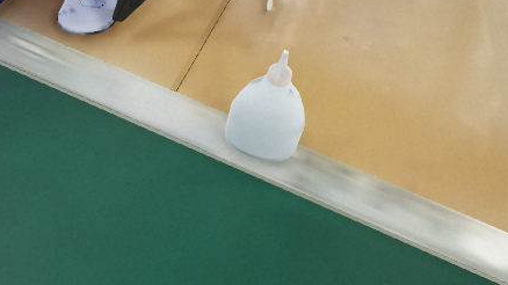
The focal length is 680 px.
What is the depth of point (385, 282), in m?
0.457
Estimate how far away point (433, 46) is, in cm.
59.8
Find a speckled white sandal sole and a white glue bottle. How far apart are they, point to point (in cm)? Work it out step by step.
Speckled white sandal sole: at (88, 9), depth ≈ 57.4 cm
White glue bottle: at (273, 114), depth ≈ 45.7 cm
Offset in the image plane ≈ 16.2 cm
Depth offset = 57.4 - 45.7 = 11.7 cm
Distance = sqrt(offset in the image plane^2 + depth offset^2) = sqrt(16.2^2 + 11.7^2) = 20.0 cm
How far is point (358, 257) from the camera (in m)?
0.466
